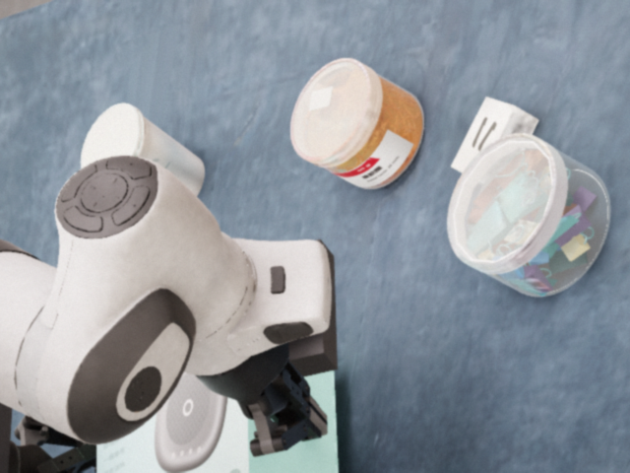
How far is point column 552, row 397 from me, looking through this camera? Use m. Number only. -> 2.05
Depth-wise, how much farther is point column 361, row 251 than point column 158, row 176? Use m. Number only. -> 0.40
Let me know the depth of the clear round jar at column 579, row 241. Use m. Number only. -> 2.05
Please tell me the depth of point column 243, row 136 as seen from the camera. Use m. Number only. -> 2.42
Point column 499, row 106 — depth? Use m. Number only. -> 2.16
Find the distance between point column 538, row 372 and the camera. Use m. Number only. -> 2.07
